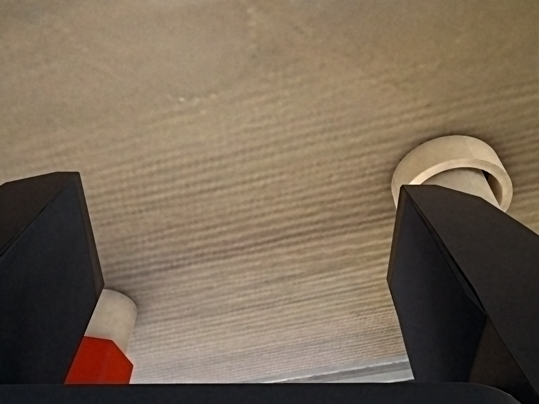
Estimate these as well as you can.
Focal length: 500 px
**What is the lateral distance, with direction, from the gripper tips to the wooden ring near (x=464, y=150)?
(A) left by 3.0 inches
(B) right by 3.0 inches**
B

**Follow the gripper's pointing line: does it get within 1.6 inches of the spot at (x=12, y=8)?
(A) No
(B) Yes**
A

**Hey, is the spot at (x=29, y=157) within 10 inches of your fingertips right now?
(A) No
(B) Yes**
B

